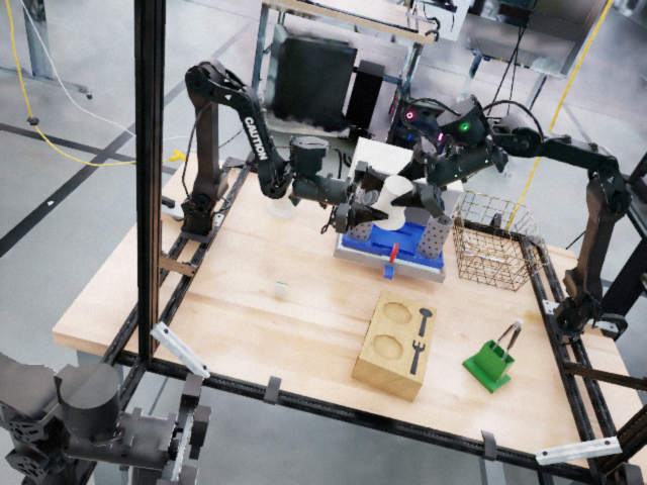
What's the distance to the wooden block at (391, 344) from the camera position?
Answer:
~39.0 inches.
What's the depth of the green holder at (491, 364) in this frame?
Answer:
~40.2 inches.
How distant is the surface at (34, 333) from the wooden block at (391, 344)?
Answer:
~59.5 inches.
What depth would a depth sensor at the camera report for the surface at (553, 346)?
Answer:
~45.9 inches.
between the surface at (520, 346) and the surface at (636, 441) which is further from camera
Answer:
The surface at (520, 346).
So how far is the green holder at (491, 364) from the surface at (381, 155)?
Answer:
~23.2 inches.
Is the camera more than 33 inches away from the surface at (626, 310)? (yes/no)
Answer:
Yes.
